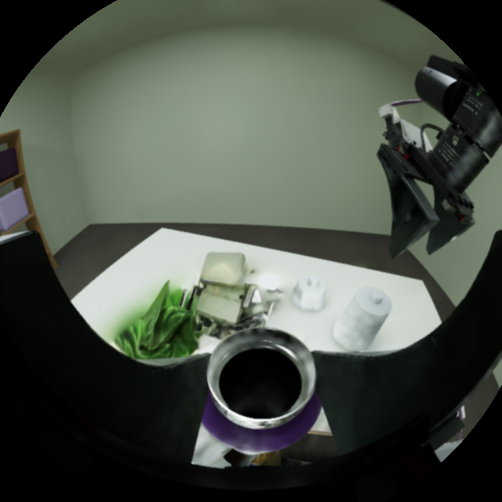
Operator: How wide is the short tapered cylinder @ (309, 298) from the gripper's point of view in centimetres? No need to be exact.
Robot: 10 cm
